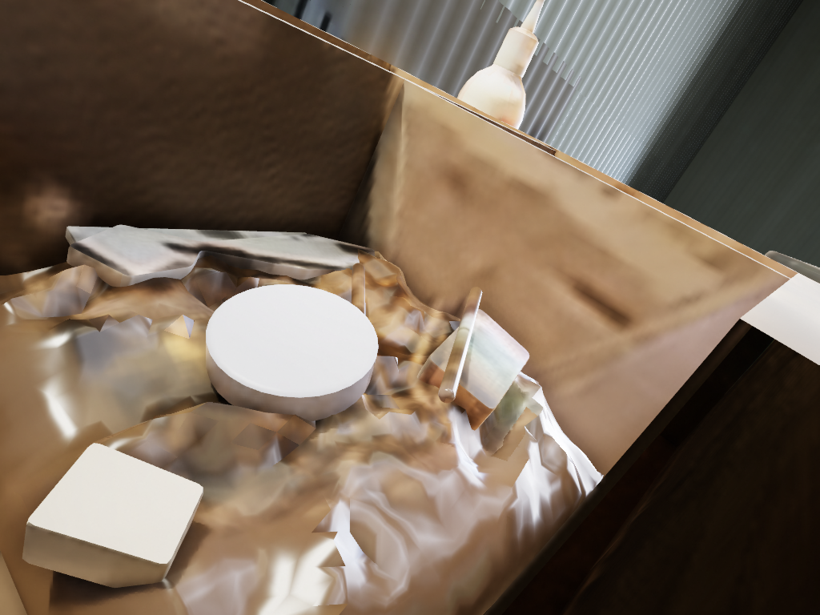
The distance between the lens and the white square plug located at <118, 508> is 0.05 m.
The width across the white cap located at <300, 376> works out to 0.03 m.
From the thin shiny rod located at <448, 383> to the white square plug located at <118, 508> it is 0.05 m.
